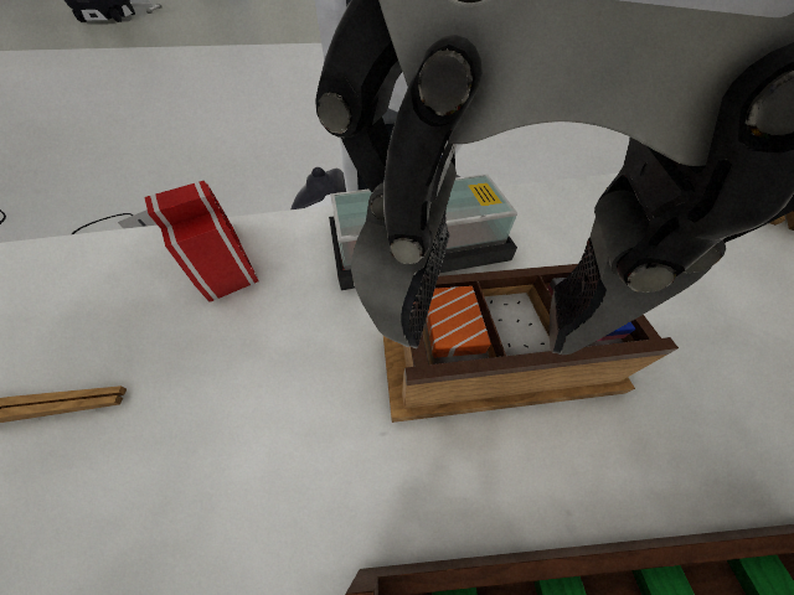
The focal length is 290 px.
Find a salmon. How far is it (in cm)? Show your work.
Position in the image: (465, 322)
Edges: (455, 287), (460, 355)
Size in pixels = √((460 − 455)² + (355 − 287)²) = 68 px
Actual size ≈ 3.9 cm
Depth = focal length × actual size / size in pixels = 290 × 3.9 / 68 = 16.6 cm
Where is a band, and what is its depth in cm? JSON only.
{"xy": [211, 272], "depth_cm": 21.2}
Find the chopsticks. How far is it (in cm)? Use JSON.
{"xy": [46, 404], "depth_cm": 17.3}
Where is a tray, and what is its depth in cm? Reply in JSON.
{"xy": [483, 258], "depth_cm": 24.6}
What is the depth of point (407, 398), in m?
0.15
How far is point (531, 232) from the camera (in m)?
0.28
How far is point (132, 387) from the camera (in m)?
0.19
